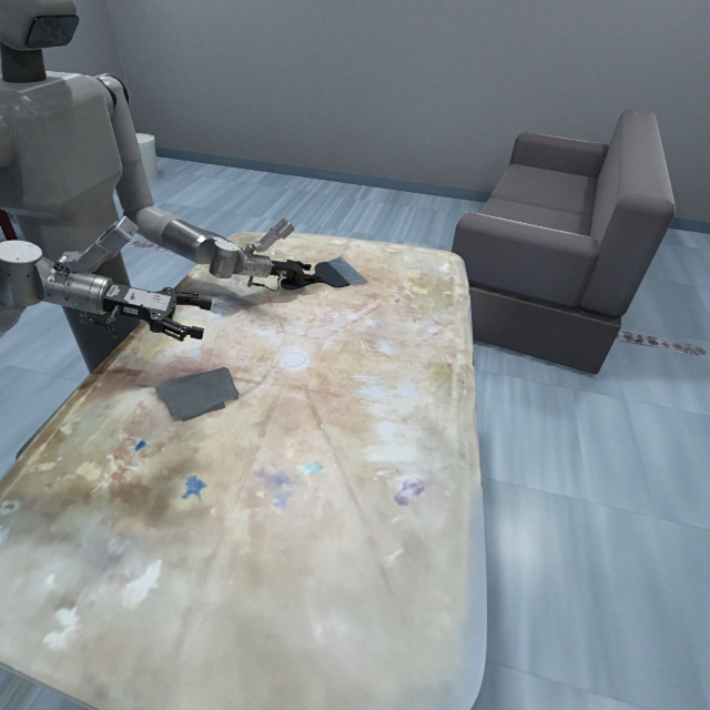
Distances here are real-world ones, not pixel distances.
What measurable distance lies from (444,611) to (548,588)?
94.3 cm

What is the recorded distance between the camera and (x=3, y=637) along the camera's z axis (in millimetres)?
616

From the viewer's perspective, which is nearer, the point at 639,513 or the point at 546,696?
the point at 546,696

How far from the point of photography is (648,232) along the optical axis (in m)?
1.74

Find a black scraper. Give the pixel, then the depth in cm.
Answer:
(338, 269), 138.9 cm

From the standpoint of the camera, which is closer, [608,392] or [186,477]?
[186,477]

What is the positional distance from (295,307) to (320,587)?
72.2cm

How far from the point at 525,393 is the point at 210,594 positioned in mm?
1707

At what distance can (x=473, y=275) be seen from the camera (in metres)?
2.12

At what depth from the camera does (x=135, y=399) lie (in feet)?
3.12

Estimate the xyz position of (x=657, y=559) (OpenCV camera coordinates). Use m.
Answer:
(0.963, 0.652, 1.505)

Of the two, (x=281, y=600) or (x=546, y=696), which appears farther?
(x=546, y=696)

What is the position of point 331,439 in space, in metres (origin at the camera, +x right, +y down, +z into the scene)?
(-0.045, 0.161, 0.896)

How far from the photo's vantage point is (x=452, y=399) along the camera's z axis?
0.99 meters

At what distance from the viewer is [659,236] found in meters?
1.74

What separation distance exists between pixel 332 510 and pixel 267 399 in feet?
0.94

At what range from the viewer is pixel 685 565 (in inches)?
58.87

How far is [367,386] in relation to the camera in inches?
39.89
